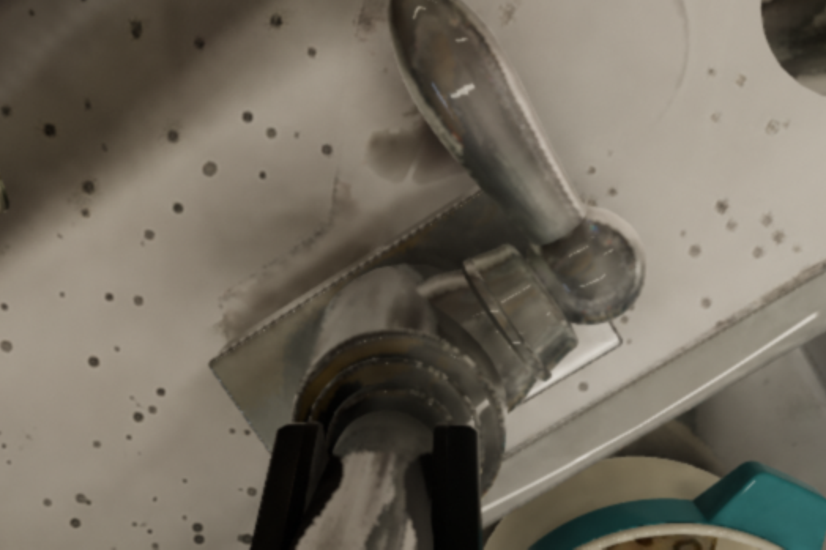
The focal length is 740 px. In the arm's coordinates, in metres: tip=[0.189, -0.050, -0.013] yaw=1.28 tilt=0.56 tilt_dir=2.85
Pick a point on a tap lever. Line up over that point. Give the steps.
Tap lever: pixel (437, 54)
Where the gripper would land: (385, 446)
Gap right in the picture ≈ 0.008 m
Gap up in the picture ≈ 0.064 m
Picture right, in the arm's axes = (cos(yaw), sin(yaw)) = (cos(1.28), sin(1.28)) = (0.287, 0.958)
Picture up, in the arm's axes = (-sin(yaw), cos(yaw)) = (-0.958, 0.287)
Move = gap right * picture right + gap up * picture up = 0.008 * (0.287, 0.958) + 0.064 * (-0.958, 0.287) = (-0.059, 0.026) m
New position = tip + move = (0.189, -0.050) + (-0.059, 0.026) = (0.130, -0.024) m
Length of the move = sqrt((-0.059)^2 + 0.026^2) = 0.064 m
Lined up already (within 0.02 m)? 0.064 >= 0.02, so no
